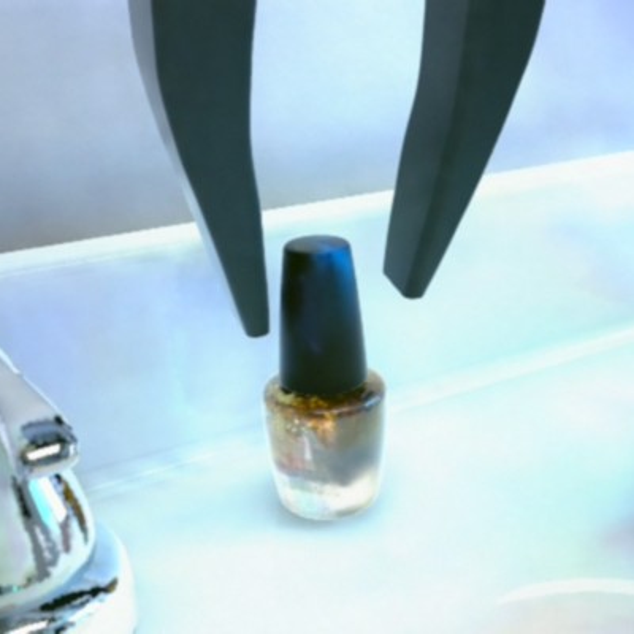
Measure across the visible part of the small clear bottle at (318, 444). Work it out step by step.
Physical span ≈ 3.0 cm
Opposite edges: (268, 447), (386, 441)
Apparent span = sqrt((386 - 268)^2 + (447 - 441)^2) = 118 px
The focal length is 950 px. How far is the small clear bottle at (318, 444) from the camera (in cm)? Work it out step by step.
Distance = focal length * physical span / apparent span = 950 * 3.0 / 118 = 24.2 cm
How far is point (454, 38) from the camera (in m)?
0.209
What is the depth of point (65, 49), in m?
0.241
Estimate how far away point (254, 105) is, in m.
0.273
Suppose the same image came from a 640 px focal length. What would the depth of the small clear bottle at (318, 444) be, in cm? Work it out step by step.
Distance = focal length * physical span / apparent span = 640 * 3.0 / 118 = 16.3 cm
